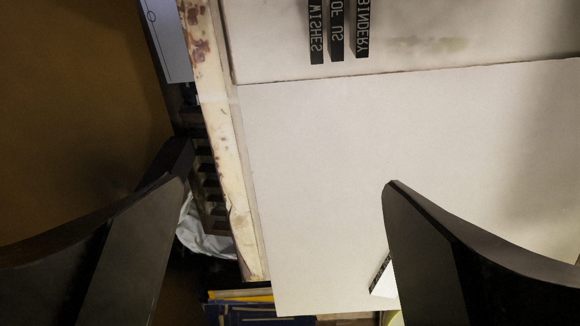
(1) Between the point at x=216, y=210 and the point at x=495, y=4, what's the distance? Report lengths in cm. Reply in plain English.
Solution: Roughly 64.7 centimetres in a straight line.
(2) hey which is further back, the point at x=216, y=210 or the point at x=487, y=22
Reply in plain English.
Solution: The point at x=216, y=210, by depth.
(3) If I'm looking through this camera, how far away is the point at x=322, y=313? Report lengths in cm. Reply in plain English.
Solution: Roughly 31.9 centimetres from the viewpoint.
